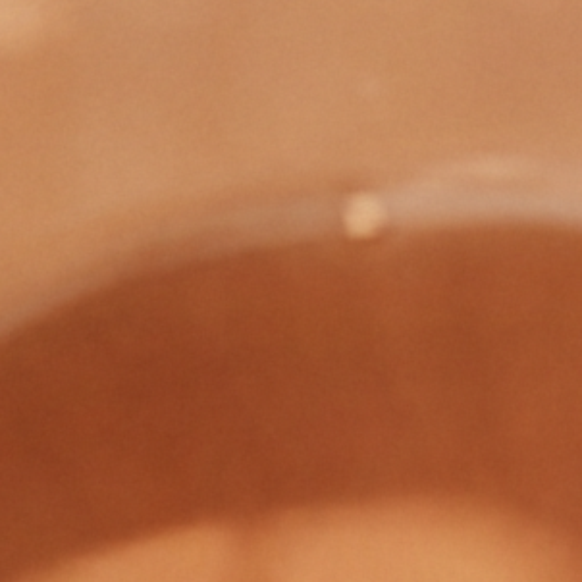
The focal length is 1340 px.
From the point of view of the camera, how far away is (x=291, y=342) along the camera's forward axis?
0.607ft

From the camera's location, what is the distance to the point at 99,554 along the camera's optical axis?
0.629ft

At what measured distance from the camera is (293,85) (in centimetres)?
17.5

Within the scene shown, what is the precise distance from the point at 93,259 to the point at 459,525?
0.095 m

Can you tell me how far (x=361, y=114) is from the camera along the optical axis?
175 mm

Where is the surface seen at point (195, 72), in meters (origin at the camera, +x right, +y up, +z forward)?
(-0.012, 0.028, 0.174)

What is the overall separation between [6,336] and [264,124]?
43 millimetres

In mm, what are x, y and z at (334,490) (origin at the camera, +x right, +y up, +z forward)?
(7, -32, 212)

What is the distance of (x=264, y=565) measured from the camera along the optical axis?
0.710 ft

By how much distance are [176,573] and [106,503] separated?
24 millimetres

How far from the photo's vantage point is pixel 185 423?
18.7 centimetres

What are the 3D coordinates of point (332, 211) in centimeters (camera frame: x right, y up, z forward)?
(0.5, 1.0, 17.1)

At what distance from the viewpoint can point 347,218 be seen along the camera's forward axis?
17.2 centimetres

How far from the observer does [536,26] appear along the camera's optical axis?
0.608 feet

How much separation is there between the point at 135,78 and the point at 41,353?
0.122ft

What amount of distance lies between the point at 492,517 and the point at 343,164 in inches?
3.26

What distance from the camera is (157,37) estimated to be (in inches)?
6.89
